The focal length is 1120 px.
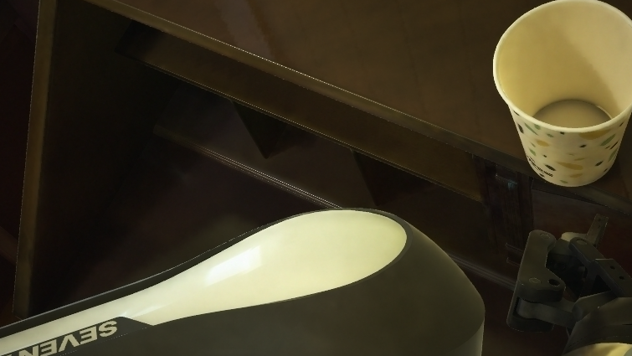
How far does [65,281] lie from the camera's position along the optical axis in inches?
42.09

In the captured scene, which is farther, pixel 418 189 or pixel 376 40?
pixel 418 189

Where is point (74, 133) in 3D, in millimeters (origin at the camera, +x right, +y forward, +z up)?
(-215, 992, 39)

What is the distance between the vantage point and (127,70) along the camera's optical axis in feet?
3.384

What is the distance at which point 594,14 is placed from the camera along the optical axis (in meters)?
0.669

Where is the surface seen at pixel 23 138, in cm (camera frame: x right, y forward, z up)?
(-47.2, 180.3, 6.4)

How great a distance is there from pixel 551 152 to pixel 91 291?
53.4cm

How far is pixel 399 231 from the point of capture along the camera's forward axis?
37.5cm

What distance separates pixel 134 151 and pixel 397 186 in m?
0.264

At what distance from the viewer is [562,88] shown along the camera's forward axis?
2.423ft

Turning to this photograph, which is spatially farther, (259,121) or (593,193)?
(259,121)

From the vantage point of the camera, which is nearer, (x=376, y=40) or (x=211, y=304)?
(x=211, y=304)

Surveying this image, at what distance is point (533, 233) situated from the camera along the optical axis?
1.912 ft

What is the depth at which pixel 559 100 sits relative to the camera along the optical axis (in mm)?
749

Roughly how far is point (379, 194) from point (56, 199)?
0.292 meters

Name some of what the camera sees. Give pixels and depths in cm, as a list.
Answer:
- white patterned coffee cup (568,123): 74.3 cm

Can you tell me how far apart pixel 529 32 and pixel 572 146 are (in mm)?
76

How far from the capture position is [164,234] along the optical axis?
3.503ft
